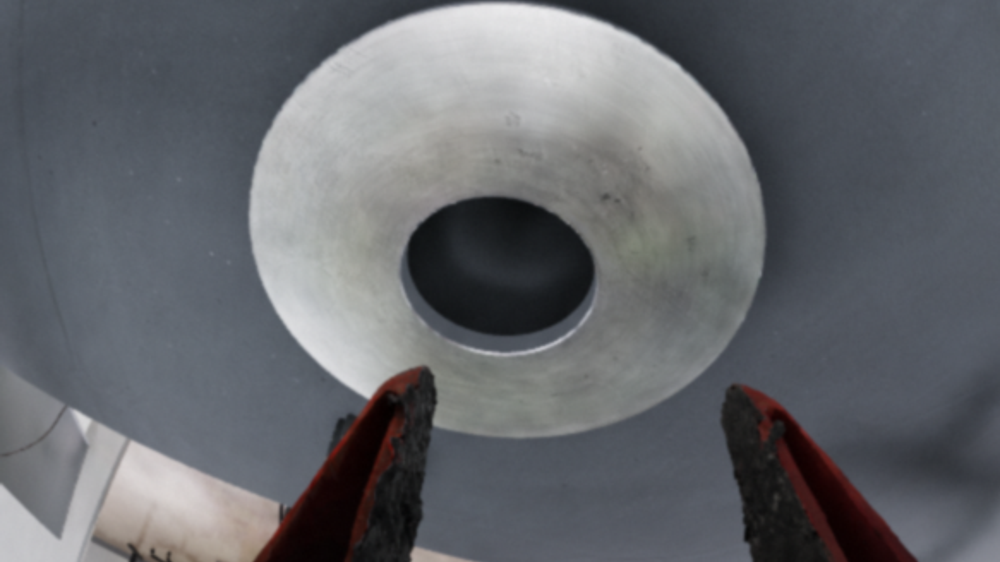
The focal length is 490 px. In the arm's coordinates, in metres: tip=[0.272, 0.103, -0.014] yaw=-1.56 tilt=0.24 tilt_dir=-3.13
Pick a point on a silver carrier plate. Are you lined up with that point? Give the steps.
Silver carrier plate: at (486, 117)
Spot straight below the gripper: (578, 225)
Gap right in the picture ~ -0.021 m
Gap up in the picture ~ 0.047 m
Picture right, in the arm's axes = (cos(yaw), sin(yaw)) = (cos(-1.56), sin(-1.56)) = (0.011, -1.000)
Picture up, in the arm's axes = (-sin(yaw), cos(yaw)) = (1.000, 0.011)
Move = gap right * picture right + gap up * picture up = -0.021 * (0.011, -1.000) + 0.047 * (1.000, 0.011) = (0.047, 0.022) m
New position = tip + move = (0.272, 0.103) + (0.047, 0.022) = (0.319, 0.125) m
Length of the move = sqrt(0.047**2 + 0.022**2) = 0.052 m
Lined up (within 0.02 m)? 0.052 >= 0.02, so no
